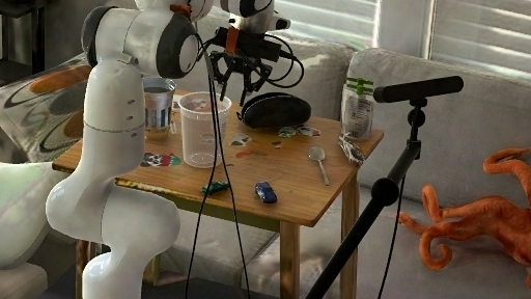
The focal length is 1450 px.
wondering how long the black glasses case is

It's 0.16 metres long.

What depth would a depth sensor at the camera report for the black glasses case?

Looks like 3.33 metres.

